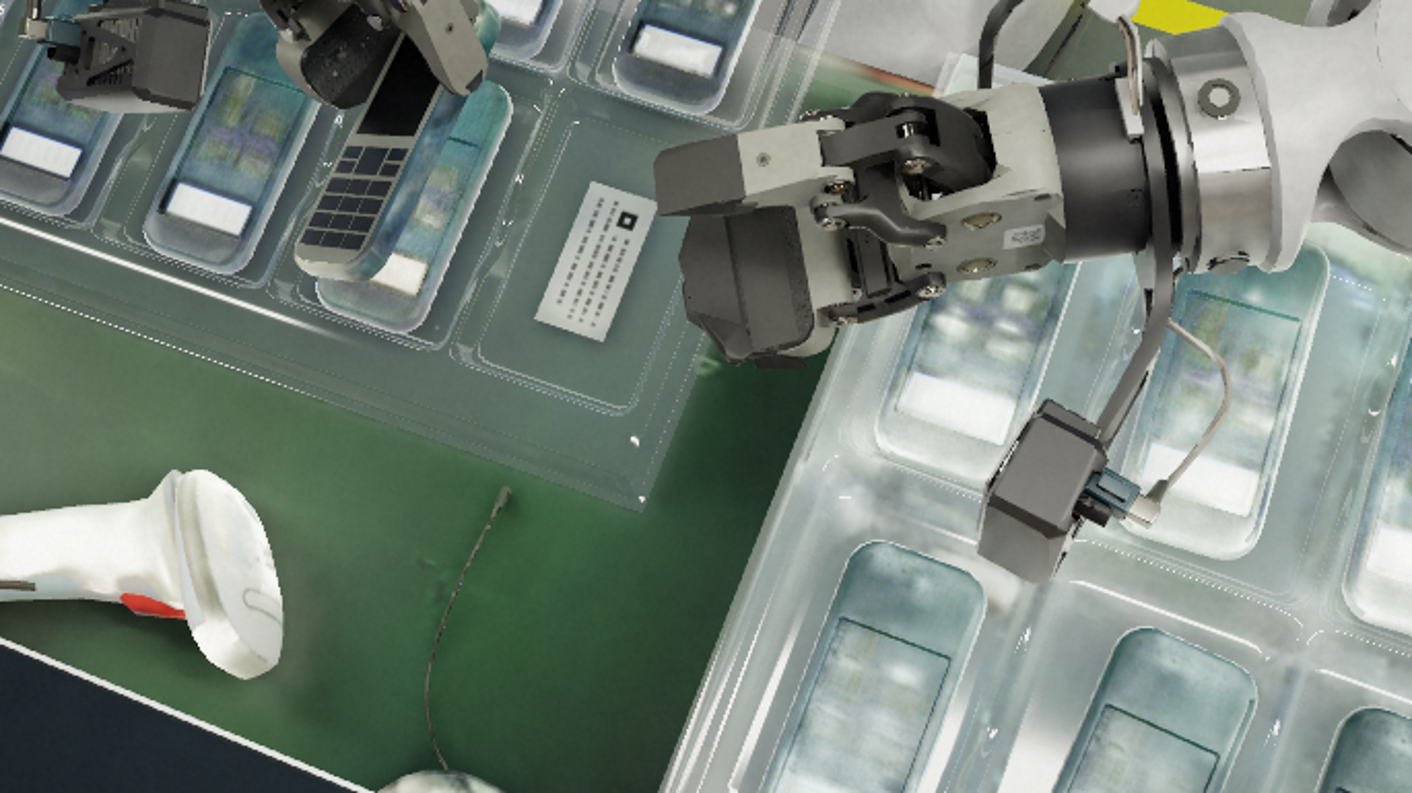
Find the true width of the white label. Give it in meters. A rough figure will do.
About 0.03 m
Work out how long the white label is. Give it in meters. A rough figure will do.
About 0.07 m
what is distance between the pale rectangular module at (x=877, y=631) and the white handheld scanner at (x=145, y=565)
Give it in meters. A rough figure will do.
About 0.33 m
